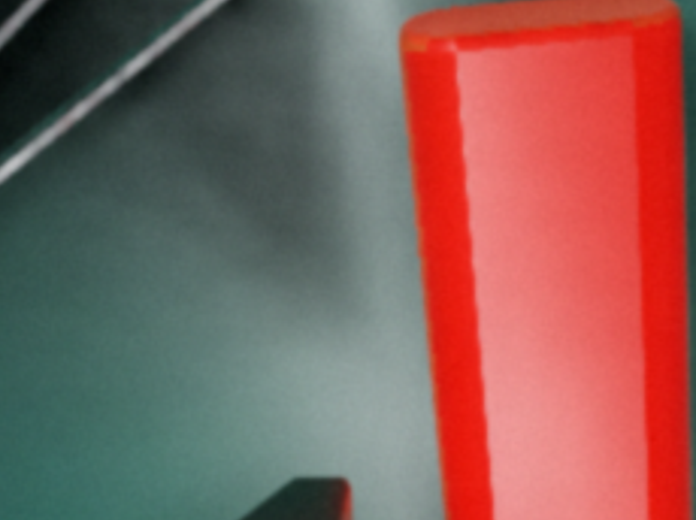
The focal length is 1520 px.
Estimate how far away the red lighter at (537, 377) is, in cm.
11.7
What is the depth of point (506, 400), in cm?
11.8
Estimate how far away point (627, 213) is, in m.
0.111
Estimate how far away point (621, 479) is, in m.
0.120
